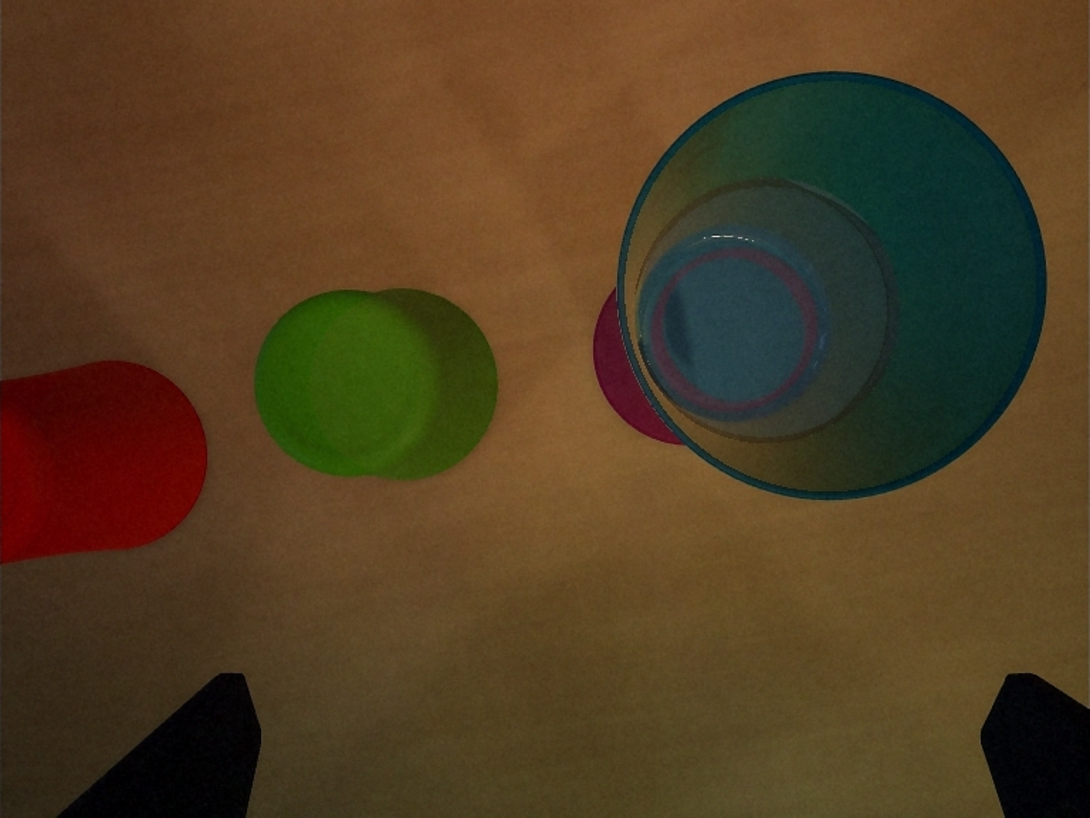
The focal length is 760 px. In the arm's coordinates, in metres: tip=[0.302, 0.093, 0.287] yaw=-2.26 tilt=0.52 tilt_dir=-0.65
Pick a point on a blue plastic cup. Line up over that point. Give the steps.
Blue plastic cup: at (904, 271)
Where the gripper would land: (581, 493)
Gap right in the picture ≈ 0.071 m
Gap up in the picture ≈ 0.069 m
Picture right, in the arm's axes = (cos(yaw), sin(yaw)) = (cos(-2.26), sin(-2.26)) = (-0.636, -0.772)
Picture up, in the arm's axes = (-sin(yaw), cos(yaw)) = (0.772, -0.636)
Move = gap right × picture right + gap up × picture up = 0.071 × (-0.636, -0.772) + 0.069 × (0.772, -0.636) = (0.008, -0.099) m
Goal = tip + move = (0.302, 0.093) + (0.008, -0.099) = (0.310, -0.006) m
Distance to move = √(0.008² + (-0.099)²) = 0.099 m
Lined up before the move (within 0.02 m)? 0.099 ≥ 0.02, so no
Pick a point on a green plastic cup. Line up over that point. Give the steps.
Green plastic cup: at (426, 372)
Where the gripper would land: (581, 493)
Gap right in the picture ≈ -0.047 m
Gap up in the picture ≈ 0.046 m
Picture right, in the arm's axes = (cos(yaw), sin(yaw)) = (cos(-2.26), sin(-2.26)) = (-0.636, -0.772)
Picture up, in the arm's axes = (-sin(yaw), cos(yaw)) = (0.772, -0.636)
Move = gap right × picture right + gap up × picture up = -0.047 × (-0.636, -0.772) + 0.046 × (0.772, -0.636) = (0.065, 0.007) m
Goal = tip + move = (0.302, 0.093) + (0.065, 0.007) = (0.367, 0.100) m
Distance to move = √(0.065² + 0.007²) = 0.065 m
Lined up before the move (within 0.02 m)? 0.065 ≥ 0.02, so no
